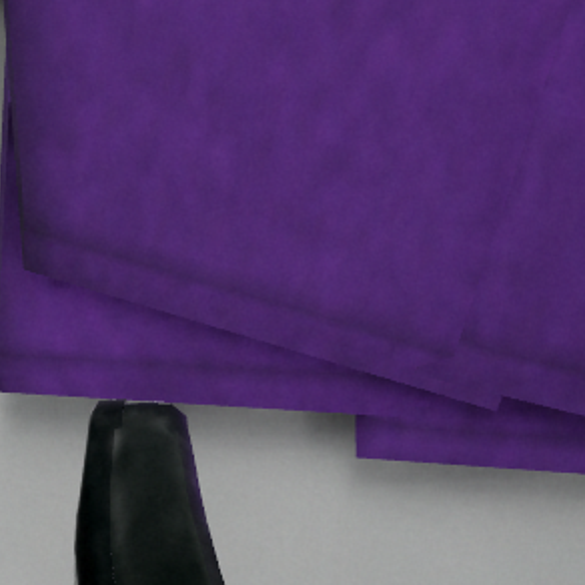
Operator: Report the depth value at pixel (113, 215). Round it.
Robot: About 0.15 metres
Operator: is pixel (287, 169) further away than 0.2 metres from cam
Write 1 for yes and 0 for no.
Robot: 0
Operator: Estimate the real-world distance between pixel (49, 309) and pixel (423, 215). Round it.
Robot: About 0.04 metres
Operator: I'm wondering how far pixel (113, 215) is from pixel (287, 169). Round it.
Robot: About 0.02 metres
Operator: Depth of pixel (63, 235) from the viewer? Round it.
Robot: About 0.16 metres
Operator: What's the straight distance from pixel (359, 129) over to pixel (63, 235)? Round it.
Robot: About 0.03 metres
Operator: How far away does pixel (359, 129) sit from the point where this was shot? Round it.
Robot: About 0.15 metres
